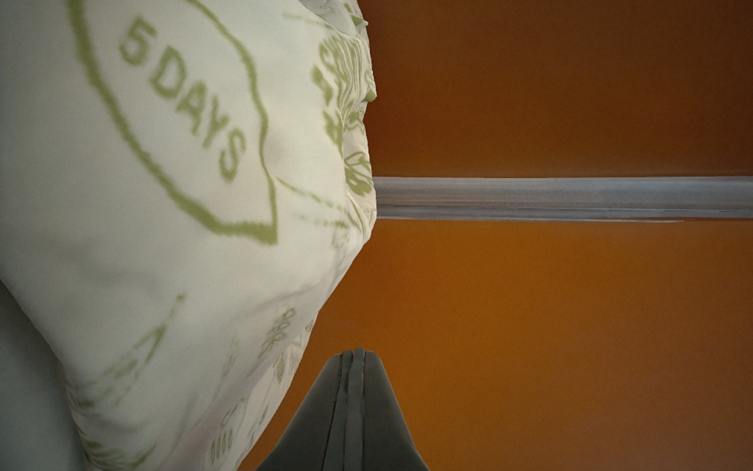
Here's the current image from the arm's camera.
[INFO] finger alignment to point <651, 383>: Right 252 millimetres; down 236 millimetres
[INFO] point <698, 374> from gripper fingertips: 443 millimetres
[INFO] point <651, 383> offset from the gripper tips along pointing direction: 233 millimetres
[INFO] Up/down to aim the gripper at point <216, 151> (camera frame): Up
[INFO] point <216, 151> sideways distance from gripper: Left 23 millimetres
[INFO] forward TCP travel left to point <216, 151>: 6 millimetres
